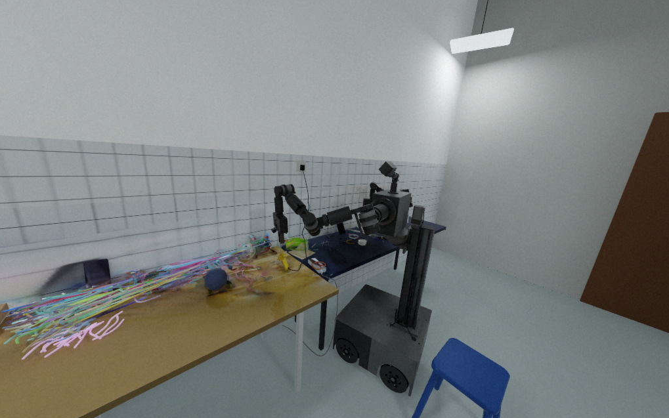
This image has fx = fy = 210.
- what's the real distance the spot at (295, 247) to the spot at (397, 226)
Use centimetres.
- 76cm
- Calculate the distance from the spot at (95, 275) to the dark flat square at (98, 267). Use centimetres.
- 4cm
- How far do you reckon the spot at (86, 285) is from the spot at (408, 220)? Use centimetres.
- 262cm
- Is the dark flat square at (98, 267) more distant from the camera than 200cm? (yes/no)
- no
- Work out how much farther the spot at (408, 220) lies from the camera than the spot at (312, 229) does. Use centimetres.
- 152cm
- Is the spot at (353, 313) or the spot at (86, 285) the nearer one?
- the spot at (86, 285)
